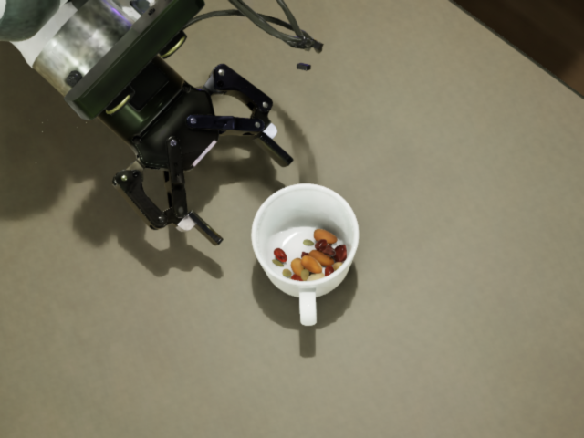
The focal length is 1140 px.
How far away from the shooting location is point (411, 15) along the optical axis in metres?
1.099

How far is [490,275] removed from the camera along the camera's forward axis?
3.318 feet

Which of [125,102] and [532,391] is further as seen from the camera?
[532,391]

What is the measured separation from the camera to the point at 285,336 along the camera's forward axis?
1000 mm

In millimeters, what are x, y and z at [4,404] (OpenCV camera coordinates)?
(-251, 162, 990)

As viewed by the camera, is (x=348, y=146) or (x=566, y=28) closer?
(x=348, y=146)

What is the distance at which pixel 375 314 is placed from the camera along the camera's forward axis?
100.4cm

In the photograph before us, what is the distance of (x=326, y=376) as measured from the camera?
987 mm

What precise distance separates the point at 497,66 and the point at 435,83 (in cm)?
6.2

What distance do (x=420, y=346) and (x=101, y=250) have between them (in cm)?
30.0

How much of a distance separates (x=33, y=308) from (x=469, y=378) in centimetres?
39.1

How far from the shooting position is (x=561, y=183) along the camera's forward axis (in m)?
1.037

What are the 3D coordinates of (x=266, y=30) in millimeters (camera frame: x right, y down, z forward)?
(-18, -138, 832)

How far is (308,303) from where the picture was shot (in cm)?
93.9

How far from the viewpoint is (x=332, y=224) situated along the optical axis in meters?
1.014

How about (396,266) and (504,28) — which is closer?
(396,266)

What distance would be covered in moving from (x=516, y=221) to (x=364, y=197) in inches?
5.45
